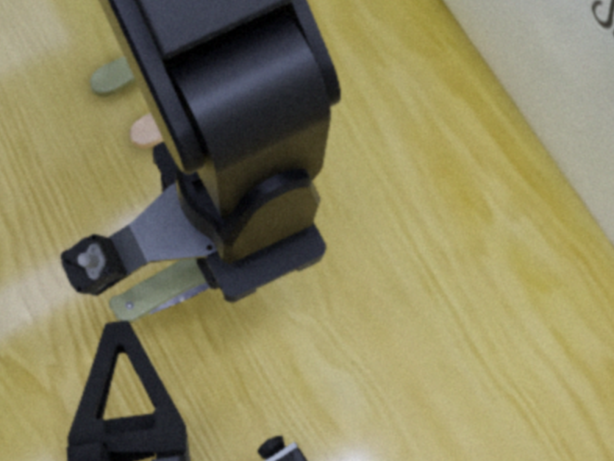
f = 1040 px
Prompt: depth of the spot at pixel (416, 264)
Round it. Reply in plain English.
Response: Estimated at 0.83m.

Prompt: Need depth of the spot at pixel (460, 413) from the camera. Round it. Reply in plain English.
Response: Its depth is about 0.79m.

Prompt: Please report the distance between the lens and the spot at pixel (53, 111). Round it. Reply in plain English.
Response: 0.83m, roughly.

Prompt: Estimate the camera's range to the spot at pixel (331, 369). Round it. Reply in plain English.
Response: About 0.79m.

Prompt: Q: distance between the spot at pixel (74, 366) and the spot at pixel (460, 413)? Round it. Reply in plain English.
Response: Approximately 0.29m.

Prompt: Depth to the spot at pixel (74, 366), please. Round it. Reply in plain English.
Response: Maybe 0.77m.

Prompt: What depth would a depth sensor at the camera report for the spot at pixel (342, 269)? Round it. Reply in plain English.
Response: The camera is 0.82m from the spot at pixel (342, 269).

